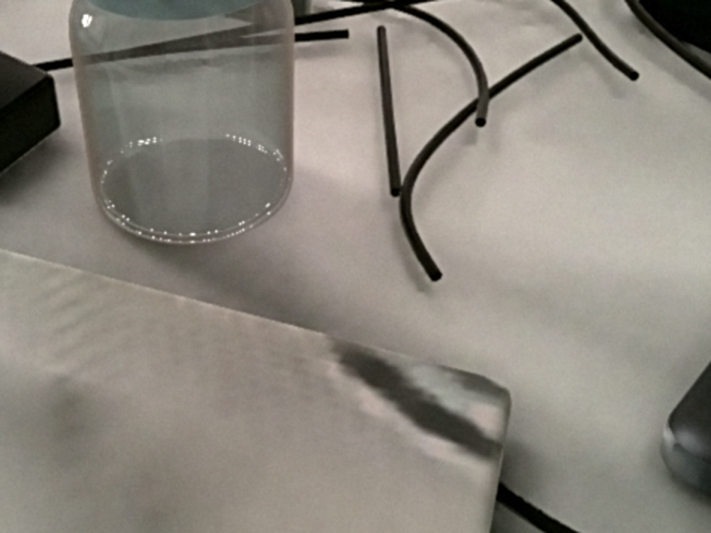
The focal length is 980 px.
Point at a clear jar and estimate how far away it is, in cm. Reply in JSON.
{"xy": [157, 136], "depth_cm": 28.3}
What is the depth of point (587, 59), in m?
0.406
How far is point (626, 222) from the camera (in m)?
0.320
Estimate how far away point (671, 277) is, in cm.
29.8
